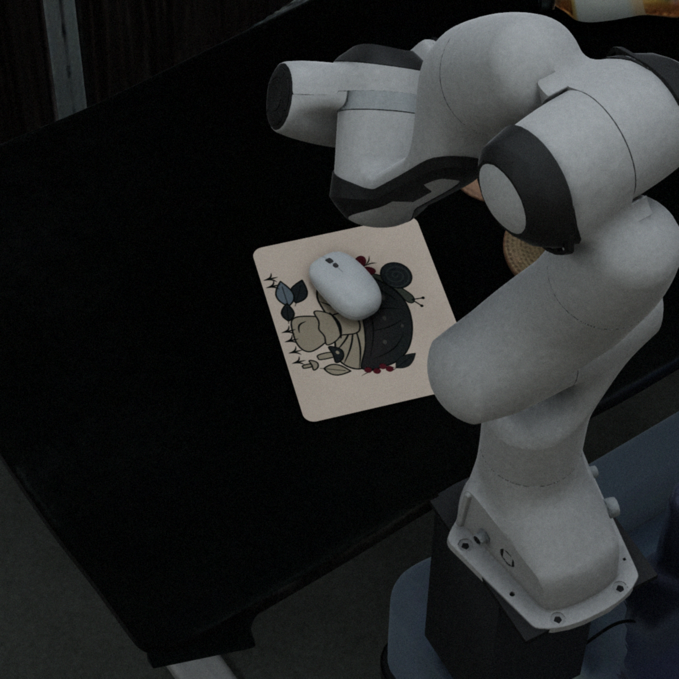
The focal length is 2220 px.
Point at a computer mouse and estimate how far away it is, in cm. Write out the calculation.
Position in the image: (342, 278)
Edges: (327, 302), (365, 268)
Apparent size = √((365 − 327)² + (302 − 268)²) = 51 px
Real size ≈ 6.0 cm
Depth = focal length × real size / apparent size = 2220 × 6.0 / 51 = 261.2 cm
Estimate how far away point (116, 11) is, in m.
3.485
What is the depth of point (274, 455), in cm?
252.9
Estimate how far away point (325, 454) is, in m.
2.530
